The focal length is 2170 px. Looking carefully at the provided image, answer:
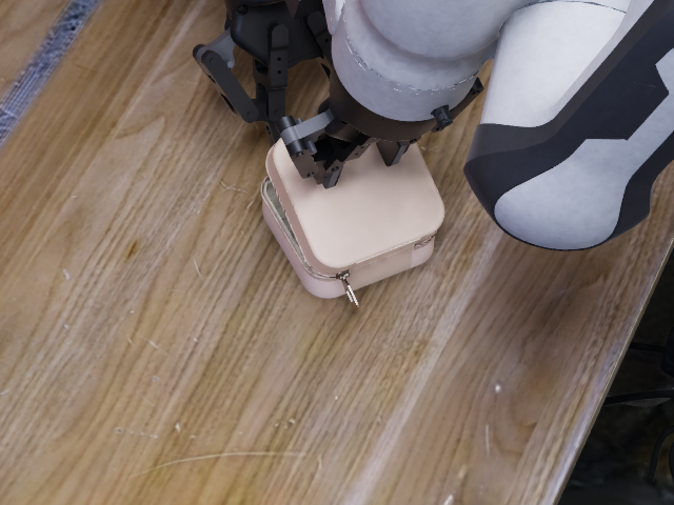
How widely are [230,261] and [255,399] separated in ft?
0.370

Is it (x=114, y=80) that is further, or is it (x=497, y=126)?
(x=114, y=80)

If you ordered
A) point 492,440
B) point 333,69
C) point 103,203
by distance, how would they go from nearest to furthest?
point 333,69
point 492,440
point 103,203

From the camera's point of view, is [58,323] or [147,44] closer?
[58,323]

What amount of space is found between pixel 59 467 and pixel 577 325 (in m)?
0.357

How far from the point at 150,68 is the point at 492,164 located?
1.684ft

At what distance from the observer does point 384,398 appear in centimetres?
141.9

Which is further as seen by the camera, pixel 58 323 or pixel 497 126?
pixel 58 323

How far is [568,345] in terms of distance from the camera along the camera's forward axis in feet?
4.747

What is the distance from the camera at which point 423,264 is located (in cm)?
148.4

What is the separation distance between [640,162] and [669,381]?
1414mm

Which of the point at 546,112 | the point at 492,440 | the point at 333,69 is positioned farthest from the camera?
the point at 492,440

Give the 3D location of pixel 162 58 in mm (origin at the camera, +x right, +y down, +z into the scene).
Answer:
(-128, -142, 1589)

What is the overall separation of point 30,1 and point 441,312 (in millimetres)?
409

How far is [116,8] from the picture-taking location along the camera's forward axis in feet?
5.303

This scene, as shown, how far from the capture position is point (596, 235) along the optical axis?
44.85 inches

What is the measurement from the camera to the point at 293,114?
5.118 ft

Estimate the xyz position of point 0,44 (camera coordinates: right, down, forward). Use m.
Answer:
(-0.247, -0.153, 1.593)

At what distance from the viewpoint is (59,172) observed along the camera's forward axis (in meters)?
1.524

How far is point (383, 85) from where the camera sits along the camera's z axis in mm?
1222

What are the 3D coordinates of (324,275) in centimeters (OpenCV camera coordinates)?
(-0.8, 1.5, 143.9)

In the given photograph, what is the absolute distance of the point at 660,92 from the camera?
103.0 centimetres

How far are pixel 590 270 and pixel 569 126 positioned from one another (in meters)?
0.420
